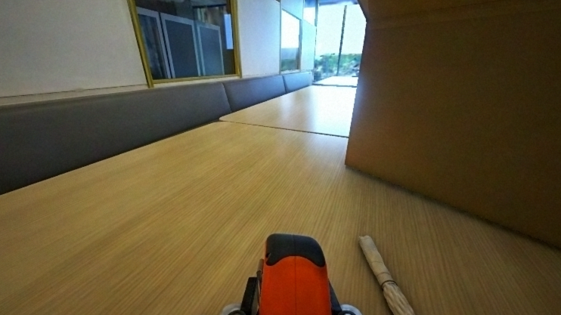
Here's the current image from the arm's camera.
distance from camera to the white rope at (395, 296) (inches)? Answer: 7.2
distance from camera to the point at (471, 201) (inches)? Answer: 11.7
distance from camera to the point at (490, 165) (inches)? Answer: 10.7
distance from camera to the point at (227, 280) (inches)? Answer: 8.1
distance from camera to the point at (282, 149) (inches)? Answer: 20.7
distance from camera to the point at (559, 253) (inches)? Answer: 9.6
